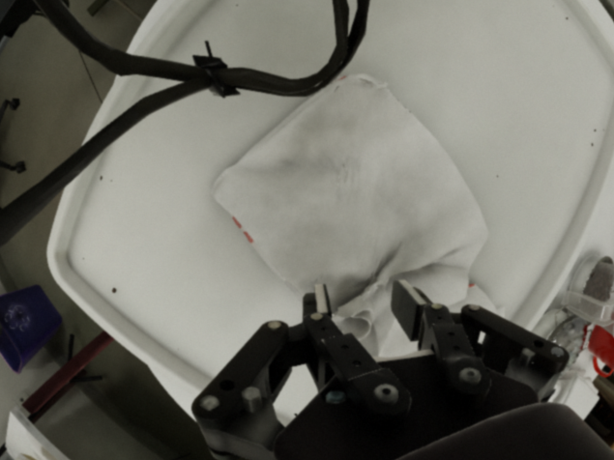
**Question:** For this image, determine the depth of point (139, 414). In metres, please. Just the number.
**Answer:** 1.135

**Question:** How far from the camera would you say the clear plastic cup at (613, 294) is in metres? Just the number.
**Answer:** 0.160

**Question:** What's the z-distance of point (426, 233) from the camera in metres? Just the number.
**Answer:** 0.174

**Question:** how far is it point (119, 142) to the clear plastic cup at (613, 294)
In metres, please. Just the number.
**Answer:** 0.517

**Question:** how far away is point (149, 28) from the camera in this shot
In metres, please. Just the number.
**Answer:** 0.179

**Question:** what is distance of point (119, 142) to the camera
In metres, please. Just the number.
**Answer:** 0.194

**Question:** If I'm looking through this camera, how far away is point (240, 16) in metres? Just the number.
**Answer:** 0.176

**Question:** What distance separates point (339, 44) from the camera in metres? Just the number.
**Answer:** 0.066

